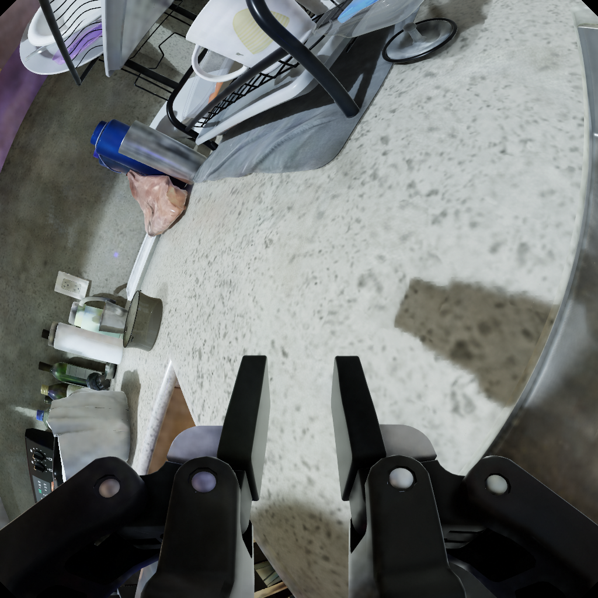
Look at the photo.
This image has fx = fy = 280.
Q1. Let me know the depth of the smoked transparent bowl at column 144, row 336.
A1. Close to 16.1 in.

Q2. what's the real distance the pinkish irregular slab at column 151, row 194 to the green bottle at column 76, row 377
A2. Close to 27.1 in.

Q3. What's the depth of the pinkish irregular slab at column 151, row 194 in this frame?
A3. Around 21.3 in.

Q4. Depth of the spot at pixel column 167, row 256 from the viewer?
A4. I'd say 20.5 in.

Q5. How much extra depth does the green bottle at column 76, row 377 have over the black dish rack at column 299, row 48?
A5. by 23.0 in

Q6. 2 in — is the spot at pixel column 443, row 319 closer than that to the camera?
A6. Nope.

Q7. Based on this photo, what's the distance between the smoked transparent bowl at column 144, row 336 and the black dish rack at column 299, row 48?
A7. I get 17.1 in.

